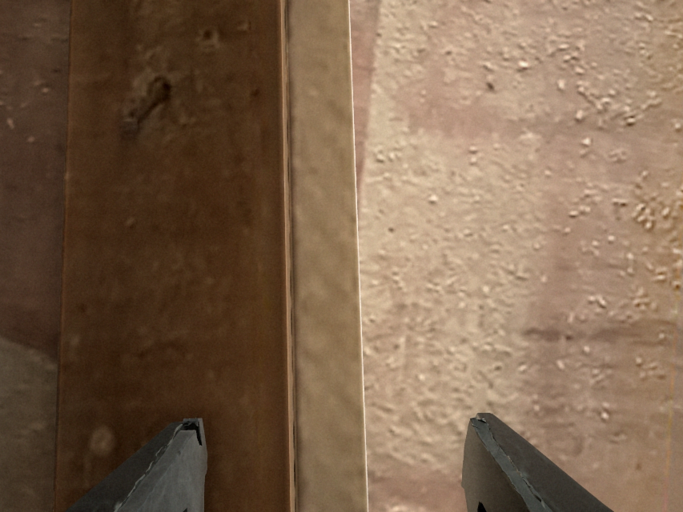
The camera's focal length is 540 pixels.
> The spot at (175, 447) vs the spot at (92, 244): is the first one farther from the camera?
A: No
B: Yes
A
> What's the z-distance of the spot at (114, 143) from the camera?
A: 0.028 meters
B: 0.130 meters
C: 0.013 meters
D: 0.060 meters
B
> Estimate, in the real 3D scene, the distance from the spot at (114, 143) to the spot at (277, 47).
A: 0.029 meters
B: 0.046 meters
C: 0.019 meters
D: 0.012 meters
B
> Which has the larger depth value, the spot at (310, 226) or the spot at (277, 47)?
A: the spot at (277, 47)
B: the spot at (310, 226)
A
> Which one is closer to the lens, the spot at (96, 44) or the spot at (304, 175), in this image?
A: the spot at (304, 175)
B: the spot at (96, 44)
A
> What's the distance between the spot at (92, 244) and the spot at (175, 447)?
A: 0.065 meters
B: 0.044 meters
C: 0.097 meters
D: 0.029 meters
A
